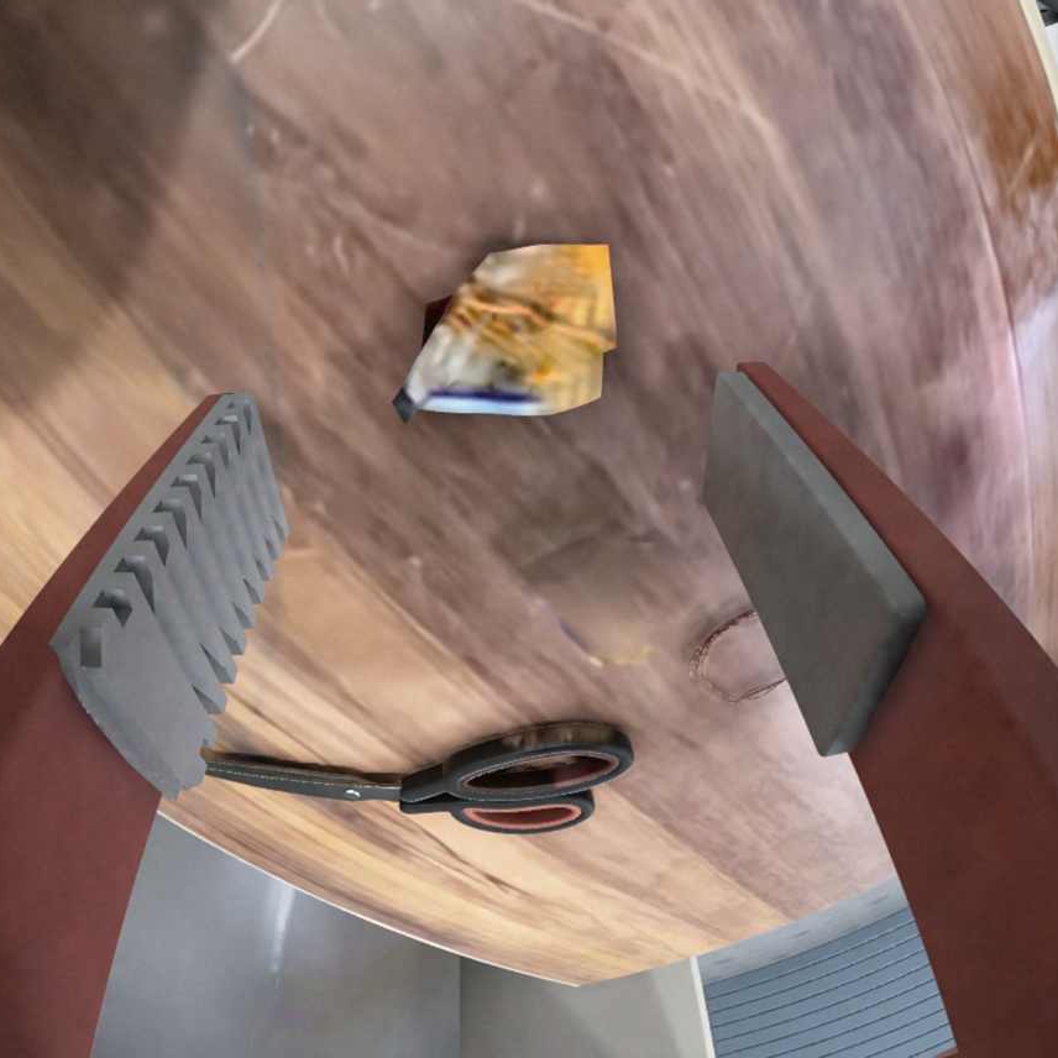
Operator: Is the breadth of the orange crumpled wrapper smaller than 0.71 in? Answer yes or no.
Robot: no
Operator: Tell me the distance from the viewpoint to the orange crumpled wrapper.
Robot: It's roughly 4.1 in from the lens.
